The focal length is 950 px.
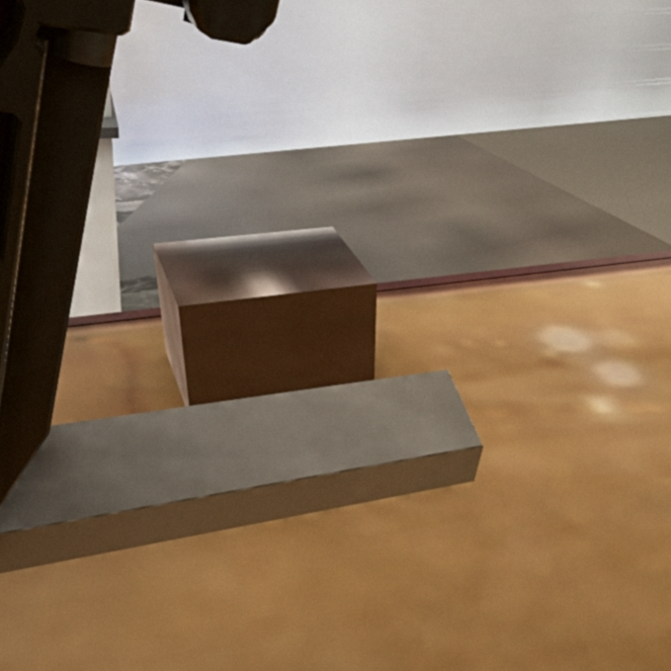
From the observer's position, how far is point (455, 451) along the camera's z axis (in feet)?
0.464

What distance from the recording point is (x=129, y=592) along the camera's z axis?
19.4 cm

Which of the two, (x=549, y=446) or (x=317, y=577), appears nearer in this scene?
(x=317, y=577)

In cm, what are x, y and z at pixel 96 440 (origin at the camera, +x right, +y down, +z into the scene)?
(-3.4, 1.5, 13.6)

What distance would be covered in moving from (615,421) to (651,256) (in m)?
0.114

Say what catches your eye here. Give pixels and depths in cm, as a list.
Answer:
- long grey bar (151,481): 13.0 cm

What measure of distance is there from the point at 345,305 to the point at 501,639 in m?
0.092

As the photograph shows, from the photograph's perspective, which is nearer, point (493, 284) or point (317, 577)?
point (317, 577)

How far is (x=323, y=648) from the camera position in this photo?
18.5 cm

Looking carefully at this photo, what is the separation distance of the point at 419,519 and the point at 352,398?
0.080m

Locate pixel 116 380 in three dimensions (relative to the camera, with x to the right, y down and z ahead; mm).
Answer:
(-60, 12, 260)

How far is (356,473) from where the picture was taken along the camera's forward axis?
13.7 cm

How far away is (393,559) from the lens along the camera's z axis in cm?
20.8

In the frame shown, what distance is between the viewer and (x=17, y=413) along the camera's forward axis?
10.2cm

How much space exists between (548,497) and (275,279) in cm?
8.7

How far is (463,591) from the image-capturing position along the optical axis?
0.201m

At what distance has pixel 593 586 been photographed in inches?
8.07

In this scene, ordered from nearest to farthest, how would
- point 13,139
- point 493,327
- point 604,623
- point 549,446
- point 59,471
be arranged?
point 13,139 < point 59,471 < point 604,623 < point 549,446 < point 493,327
